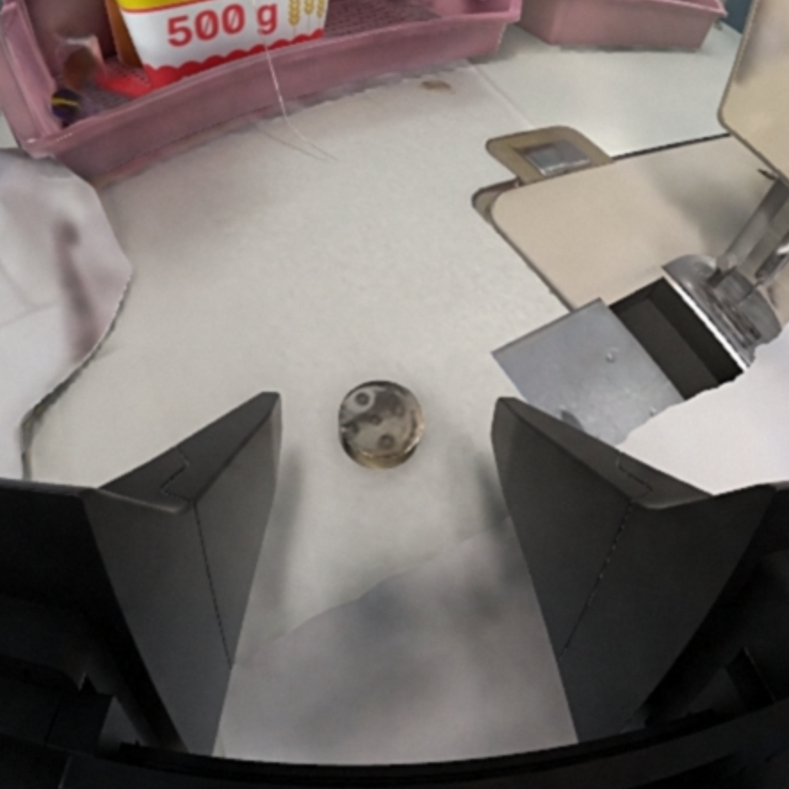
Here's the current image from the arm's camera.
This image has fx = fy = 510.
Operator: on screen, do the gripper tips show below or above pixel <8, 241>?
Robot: Below.
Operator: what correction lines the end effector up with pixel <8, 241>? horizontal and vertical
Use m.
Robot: 0.133 m to the left and 0.036 m up.
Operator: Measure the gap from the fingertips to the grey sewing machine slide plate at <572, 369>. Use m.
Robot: Around 0.070 m.
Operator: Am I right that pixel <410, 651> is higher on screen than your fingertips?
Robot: No.
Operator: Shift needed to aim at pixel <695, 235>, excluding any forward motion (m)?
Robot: 0.145 m to the right and 0.034 m up.
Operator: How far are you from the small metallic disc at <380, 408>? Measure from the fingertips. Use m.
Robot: Around 0.018 m.
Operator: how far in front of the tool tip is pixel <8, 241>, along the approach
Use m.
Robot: Around 0.065 m.
